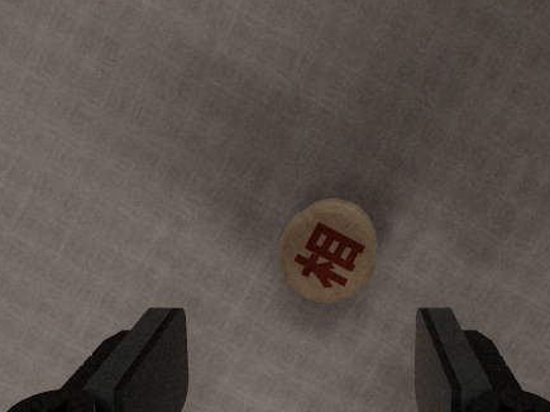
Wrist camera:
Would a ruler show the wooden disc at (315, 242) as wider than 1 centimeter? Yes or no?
yes
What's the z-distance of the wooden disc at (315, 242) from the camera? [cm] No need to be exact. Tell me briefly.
Around 15 centimeters.
